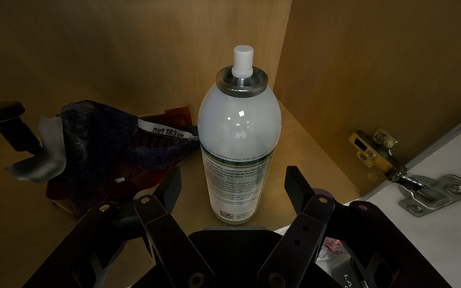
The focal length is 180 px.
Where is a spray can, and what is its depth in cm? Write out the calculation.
Pixel: (231, 172)
Opposite edges: (197, 121), (276, 146)
Size in pixels = √((276 - 197)² + (146 - 121)²) = 83 px
Actual size ≈ 5.9 cm
Distance = focal length · actual size / size in pixels = 180 · 5.9 / 83 = 12.8 cm
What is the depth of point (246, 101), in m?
0.103
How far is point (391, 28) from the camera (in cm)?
17.6
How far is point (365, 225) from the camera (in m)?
0.085
